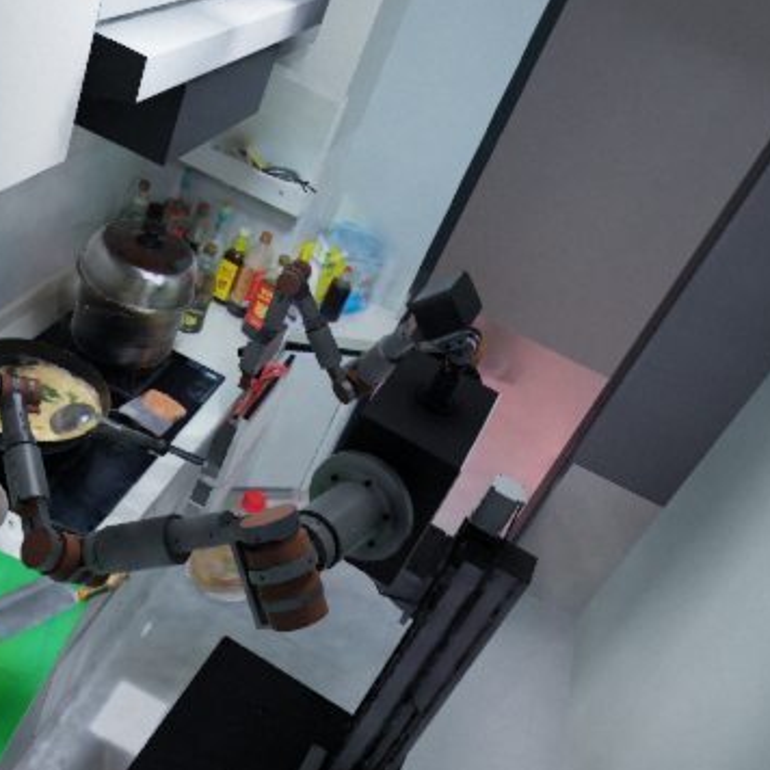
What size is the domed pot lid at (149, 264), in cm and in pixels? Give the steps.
Physical span ≈ 27.5 cm
Opposite edges: (78, 264), (196, 264)
Span in the image = 196 − 78 = 118 px
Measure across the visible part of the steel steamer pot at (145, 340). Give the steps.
Physical span ≈ 24.7 cm
Opposite edges: (76, 308), (177, 333)
Span in the image = √((177 − 76)² + (333 − 308)²) = 104 px
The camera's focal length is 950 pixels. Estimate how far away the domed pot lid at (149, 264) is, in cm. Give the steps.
Distance from the camera = focal length × physical span / span in the image = 950 × 27.5 / 118 = 221.4 cm
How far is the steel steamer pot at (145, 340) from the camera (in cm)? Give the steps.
Distance from the camera = focal length × physical span / span in the image = 950 × 24.7 / 104 = 225.6 cm
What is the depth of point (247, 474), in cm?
324.5
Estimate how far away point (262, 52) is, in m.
1.821
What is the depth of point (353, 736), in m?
1.893
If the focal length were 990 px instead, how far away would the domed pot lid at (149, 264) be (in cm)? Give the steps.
Distance from the camera = focal length × physical span / span in the image = 990 × 27.5 / 118 = 230.7 cm
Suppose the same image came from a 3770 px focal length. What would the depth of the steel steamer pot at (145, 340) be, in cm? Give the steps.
Distance from the camera = focal length × physical span / span in the image = 3770 × 24.7 / 104 = 895.4 cm
